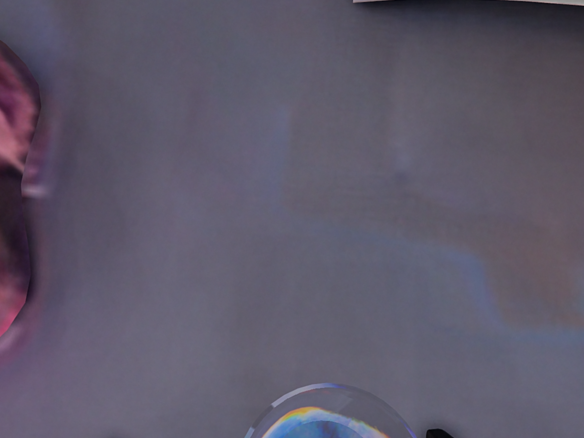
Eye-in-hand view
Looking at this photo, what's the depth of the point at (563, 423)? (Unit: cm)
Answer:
12.6 centimetres
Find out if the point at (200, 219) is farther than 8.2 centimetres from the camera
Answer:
yes
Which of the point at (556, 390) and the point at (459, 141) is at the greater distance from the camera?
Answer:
the point at (459, 141)
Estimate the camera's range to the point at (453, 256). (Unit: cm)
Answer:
14.3 centimetres
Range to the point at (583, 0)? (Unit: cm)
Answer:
16.3 centimetres
